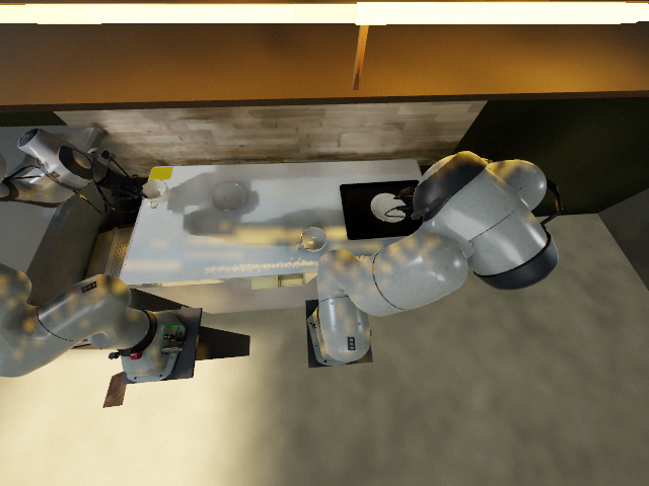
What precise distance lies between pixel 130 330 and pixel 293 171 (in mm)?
890

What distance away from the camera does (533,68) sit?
652 mm

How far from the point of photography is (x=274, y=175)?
3.796 ft

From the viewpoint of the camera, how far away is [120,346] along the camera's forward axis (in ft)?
2.07

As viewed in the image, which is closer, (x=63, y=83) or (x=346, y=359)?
(x=346, y=359)

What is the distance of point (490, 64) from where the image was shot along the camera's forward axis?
25.75 inches

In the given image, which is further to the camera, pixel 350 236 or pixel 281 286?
pixel 350 236

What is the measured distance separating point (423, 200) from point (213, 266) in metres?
0.88

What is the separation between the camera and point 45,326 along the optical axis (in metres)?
0.46

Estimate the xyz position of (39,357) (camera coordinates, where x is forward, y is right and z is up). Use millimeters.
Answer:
(468, -577, -233)

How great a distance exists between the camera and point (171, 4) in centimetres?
42.1

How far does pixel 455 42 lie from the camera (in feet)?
2.29

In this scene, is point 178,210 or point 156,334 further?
point 178,210

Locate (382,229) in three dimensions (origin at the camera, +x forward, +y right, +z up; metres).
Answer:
(1.044, 0.263, 0.062)

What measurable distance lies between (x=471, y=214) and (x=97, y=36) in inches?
41.55

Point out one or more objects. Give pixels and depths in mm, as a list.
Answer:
- cup (316, 239): 1005 mm
- saucer (228, 190): 1101 mm

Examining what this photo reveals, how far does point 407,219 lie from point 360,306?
760 millimetres

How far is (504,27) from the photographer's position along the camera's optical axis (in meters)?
0.74
